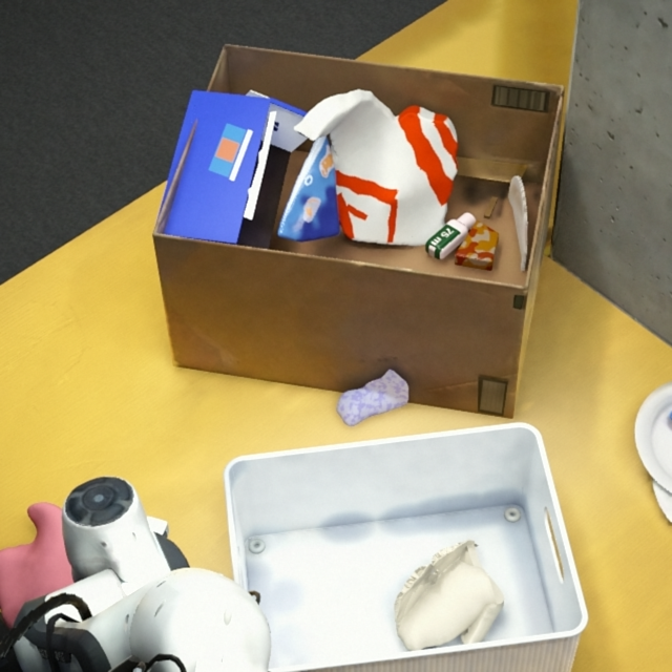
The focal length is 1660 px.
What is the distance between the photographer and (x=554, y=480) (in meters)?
2.131

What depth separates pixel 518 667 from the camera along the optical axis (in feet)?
6.118

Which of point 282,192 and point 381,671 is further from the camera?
point 282,192

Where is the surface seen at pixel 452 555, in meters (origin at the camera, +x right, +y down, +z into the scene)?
(0.140, 0.265, 2.001)

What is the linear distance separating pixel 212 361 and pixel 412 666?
0.582m

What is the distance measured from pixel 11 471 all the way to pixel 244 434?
0.308m

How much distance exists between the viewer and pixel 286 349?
2.181 meters

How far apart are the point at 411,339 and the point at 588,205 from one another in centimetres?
33.0

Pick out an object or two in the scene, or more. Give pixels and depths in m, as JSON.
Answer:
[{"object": "white cloth", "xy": [457, 594], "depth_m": 1.962}, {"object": "crumpled cloth", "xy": [381, 396], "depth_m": 2.195}, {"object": "white bag", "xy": [404, 194], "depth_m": 2.233}, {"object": "orange pack", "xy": [482, 248], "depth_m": 2.242}, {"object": "blue packet", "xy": [299, 219], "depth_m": 2.165}]

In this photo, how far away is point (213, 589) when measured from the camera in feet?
4.327

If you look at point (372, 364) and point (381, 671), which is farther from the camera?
point (372, 364)

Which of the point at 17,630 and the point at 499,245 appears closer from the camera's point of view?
the point at 17,630

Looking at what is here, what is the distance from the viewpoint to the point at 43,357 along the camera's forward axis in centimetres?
228.7

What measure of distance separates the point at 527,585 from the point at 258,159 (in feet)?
2.237

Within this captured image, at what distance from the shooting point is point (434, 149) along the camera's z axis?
2.248 metres

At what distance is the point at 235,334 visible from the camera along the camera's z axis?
2180 millimetres

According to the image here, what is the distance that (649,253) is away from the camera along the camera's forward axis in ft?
7.192

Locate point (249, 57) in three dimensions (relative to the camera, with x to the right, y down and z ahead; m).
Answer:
(-0.120, -0.385, 2.289)
